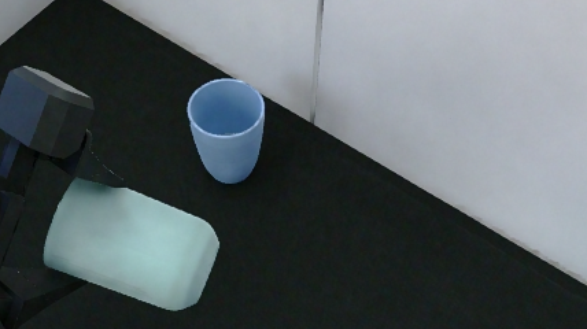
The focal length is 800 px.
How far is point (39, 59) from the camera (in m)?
0.997
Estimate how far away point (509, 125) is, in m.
0.746
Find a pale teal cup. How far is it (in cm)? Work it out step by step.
Pixel: (172, 261)
Opposite edges: (53, 215), (209, 271)
Apparent span = sqrt((209 - 53)**2 + (271 - 215)**2) = 166 px
Actual span ~ 10.8 cm
Depth = focal length * actual span / apparent span = 800 * 10.8 / 166 = 52.0 cm
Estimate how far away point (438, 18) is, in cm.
70.2
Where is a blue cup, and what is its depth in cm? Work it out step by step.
Pixel: (225, 148)
Opposite edges: (226, 79), (226, 183)
Apparent span = 183 - 79 = 104 px
Actual span ~ 11.6 cm
Depth = focal length * actual span / apparent span = 800 * 11.6 / 104 = 89.2 cm
